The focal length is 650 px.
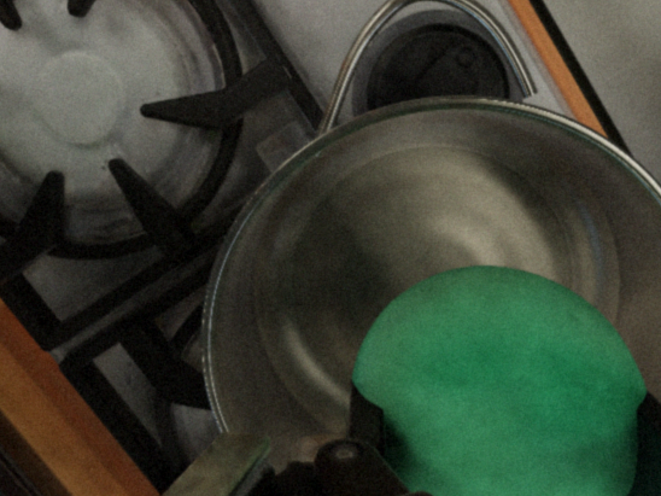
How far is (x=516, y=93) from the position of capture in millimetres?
228

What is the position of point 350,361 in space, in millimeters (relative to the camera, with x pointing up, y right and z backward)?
(-40, 7, -231)

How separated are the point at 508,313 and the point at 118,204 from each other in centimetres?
15.9

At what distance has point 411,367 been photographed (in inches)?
5.37

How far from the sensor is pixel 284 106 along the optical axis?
235 mm

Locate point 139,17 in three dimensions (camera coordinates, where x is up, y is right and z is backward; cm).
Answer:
(7.9, -6.6, -22.6)

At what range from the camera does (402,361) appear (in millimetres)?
139

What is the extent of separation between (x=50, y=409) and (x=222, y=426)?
0.466 ft

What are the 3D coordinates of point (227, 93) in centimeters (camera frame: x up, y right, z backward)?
(5.1, -3.4, -21.5)

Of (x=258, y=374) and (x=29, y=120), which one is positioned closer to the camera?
(x=258, y=374)

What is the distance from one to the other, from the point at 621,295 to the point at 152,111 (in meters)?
0.16

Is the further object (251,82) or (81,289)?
(81,289)

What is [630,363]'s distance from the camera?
14.0 centimetres

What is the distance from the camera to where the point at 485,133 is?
0.678ft

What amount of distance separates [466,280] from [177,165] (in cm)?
13.3

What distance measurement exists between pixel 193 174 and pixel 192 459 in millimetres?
116

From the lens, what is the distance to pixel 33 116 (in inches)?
9.11

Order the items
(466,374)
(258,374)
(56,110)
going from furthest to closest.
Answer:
(56,110) → (258,374) → (466,374)

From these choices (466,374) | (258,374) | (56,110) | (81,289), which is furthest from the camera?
(81,289)

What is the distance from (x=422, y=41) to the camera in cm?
21.6

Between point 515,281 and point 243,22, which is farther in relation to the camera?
point 243,22

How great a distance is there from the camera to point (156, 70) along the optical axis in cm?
22.7

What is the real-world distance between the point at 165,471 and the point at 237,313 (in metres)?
0.10
